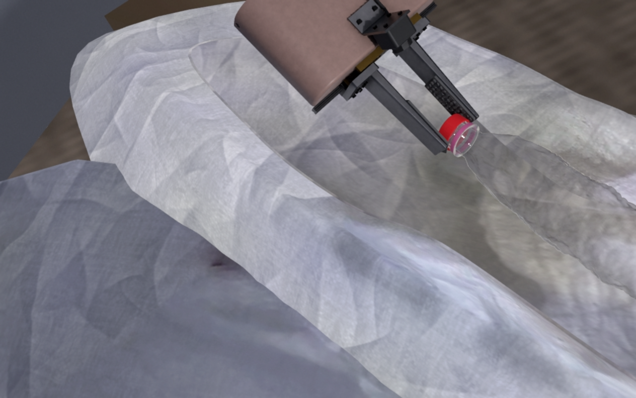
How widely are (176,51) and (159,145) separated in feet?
0.476

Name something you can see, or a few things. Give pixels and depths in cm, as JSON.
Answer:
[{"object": "red plastic bottle cap", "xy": [447, 127], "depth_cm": 54.1}, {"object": "clear plastic bottle", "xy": [546, 196], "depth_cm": 47.9}]

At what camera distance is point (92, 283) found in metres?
0.585

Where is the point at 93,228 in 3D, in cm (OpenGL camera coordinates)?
(-21.2, -2.7, -61.7)

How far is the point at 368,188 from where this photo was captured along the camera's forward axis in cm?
65.0

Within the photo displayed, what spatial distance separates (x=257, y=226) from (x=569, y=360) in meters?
0.252

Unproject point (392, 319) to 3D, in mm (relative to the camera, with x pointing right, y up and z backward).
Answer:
(53, -85, -462)

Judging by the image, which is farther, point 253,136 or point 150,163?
point 150,163

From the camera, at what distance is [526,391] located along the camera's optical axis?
0.409 metres

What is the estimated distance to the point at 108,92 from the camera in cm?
70.8

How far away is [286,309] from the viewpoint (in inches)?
20.89

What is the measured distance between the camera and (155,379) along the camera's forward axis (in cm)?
52.0

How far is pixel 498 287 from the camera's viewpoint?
460 millimetres

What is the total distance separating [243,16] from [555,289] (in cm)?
34.8

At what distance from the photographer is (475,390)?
43.3 cm

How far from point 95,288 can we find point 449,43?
0.441 m

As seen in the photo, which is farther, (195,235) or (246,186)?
(195,235)

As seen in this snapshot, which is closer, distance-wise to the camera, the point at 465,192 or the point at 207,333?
the point at 207,333
